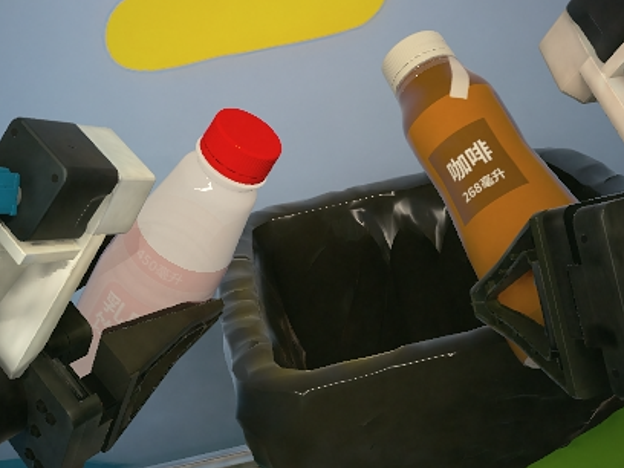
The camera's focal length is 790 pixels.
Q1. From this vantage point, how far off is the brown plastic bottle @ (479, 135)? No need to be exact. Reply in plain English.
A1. 35 centimetres from the camera.

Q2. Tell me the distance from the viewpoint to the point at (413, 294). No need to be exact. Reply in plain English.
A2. It's 69 centimetres away.

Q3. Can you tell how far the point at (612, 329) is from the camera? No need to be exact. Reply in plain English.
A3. Somewhere near 26 centimetres.

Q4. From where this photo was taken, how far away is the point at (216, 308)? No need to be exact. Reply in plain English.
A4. Maybe 36 centimetres.

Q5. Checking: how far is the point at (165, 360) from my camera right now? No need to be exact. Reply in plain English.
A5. 36 centimetres, roughly.

